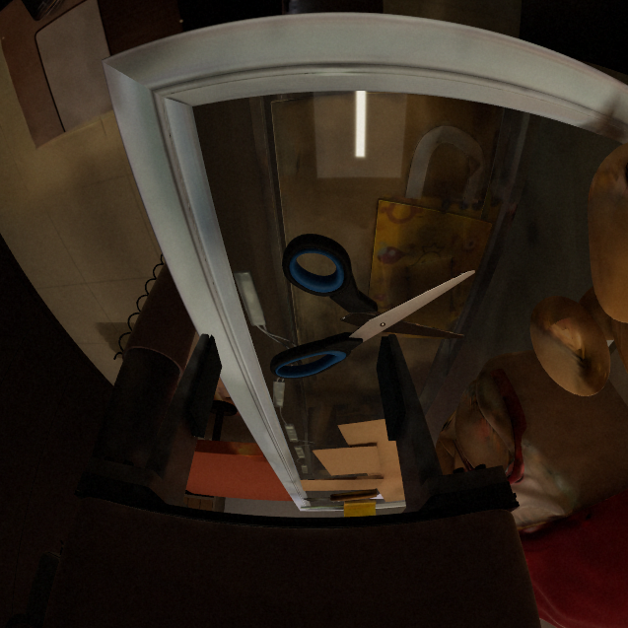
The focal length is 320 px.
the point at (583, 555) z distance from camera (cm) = 16
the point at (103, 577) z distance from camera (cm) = 5
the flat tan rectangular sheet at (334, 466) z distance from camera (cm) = 58
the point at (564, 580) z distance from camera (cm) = 17
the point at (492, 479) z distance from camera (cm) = 8
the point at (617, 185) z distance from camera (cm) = 11
